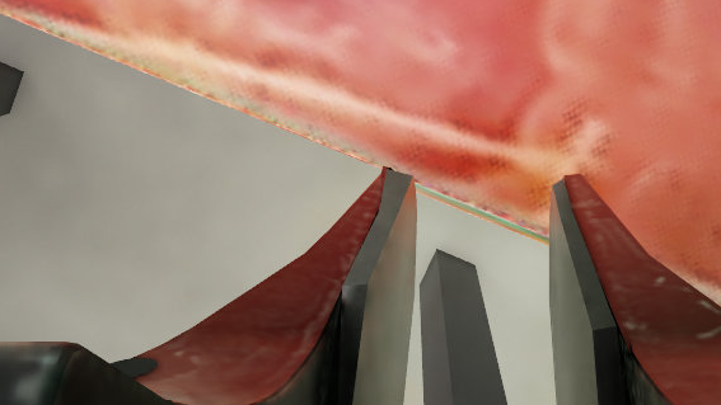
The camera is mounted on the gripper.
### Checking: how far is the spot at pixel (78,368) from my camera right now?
Approximately 0.037 m.

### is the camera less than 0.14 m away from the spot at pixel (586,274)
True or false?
True

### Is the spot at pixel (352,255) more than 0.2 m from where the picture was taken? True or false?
False

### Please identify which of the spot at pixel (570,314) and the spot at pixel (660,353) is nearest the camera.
The spot at pixel (660,353) is closer.

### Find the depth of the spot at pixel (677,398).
Approximately 0.066 m.

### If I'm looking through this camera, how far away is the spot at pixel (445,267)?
Roughly 0.881 m from the viewpoint.

